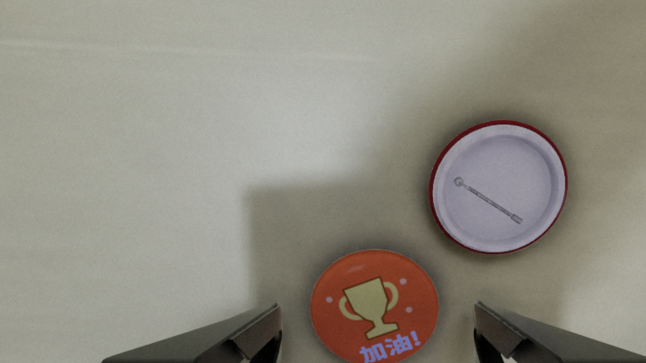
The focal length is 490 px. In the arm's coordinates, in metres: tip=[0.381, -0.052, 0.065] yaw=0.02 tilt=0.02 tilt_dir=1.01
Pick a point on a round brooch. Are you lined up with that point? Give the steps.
Round brooch: at (523, 180)
Spot straight below the gripper: (378, 312)
Gap right in the picture ≈ 0.052 m
Gap up in the picture ≈ 0.051 m
Picture right, in the arm's axes = (cos(yaw), sin(yaw)) = (cos(0.02), sin(0.02)) = (1.000, 0.020)
Picture up, in the arm's axes = (-sin(yaw), cos(yaw)) = (-0.020, 1.000)
Move = gap right × picture right + gap up × picture up = 0.052 × (1.000, 0.020) + 0.051 × (-0.020, 1.000) = (0.051, 0.052) m
Goal = tip + move = (0.381, -0.052) + (0.051, 0.052) = (0.432, 0.000) m
Length of the move = √(0.051² + 0.052²) = 0.073 m
Lined up (within 0.02 m)? 0.073 ≥ 0.02, so no
